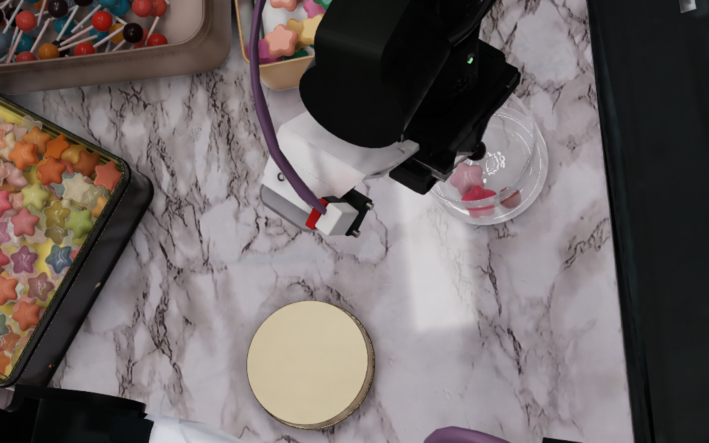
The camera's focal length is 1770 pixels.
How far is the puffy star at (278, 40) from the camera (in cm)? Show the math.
True size ≈ 2.2 cm
Edges: (265, 42), (298, 38)
Size in pixels = √((298 - 265)² + (42 - 38)²) = 33 px
Depth = focal length · true size / size in pixels = 1770 · 2.2 / 33 = 118.0 cm
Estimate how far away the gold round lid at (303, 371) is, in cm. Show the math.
True size ≈ 8.4 cm
Edges: (265, 410), (357, 318)
Size in pixels = √((357 - 265)² + (410 - 318)²) = 130 px
Depth = focal length · true size / size in pixels = 1770 · 8.4 / 130 = 114.4 cm
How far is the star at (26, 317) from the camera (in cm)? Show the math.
True size ≈ 1.9 cm
Edges: (19, 328), (35, 304)
Size in pixels = √((35 - 19)² + (328 - 304)²) = 29 px
Depth = focal length · true size / size in pixels = 1770 · 1.9 / 29 = 116.0 cm
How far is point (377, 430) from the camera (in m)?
1.140
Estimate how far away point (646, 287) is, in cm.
111.7
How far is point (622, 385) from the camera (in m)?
1.110
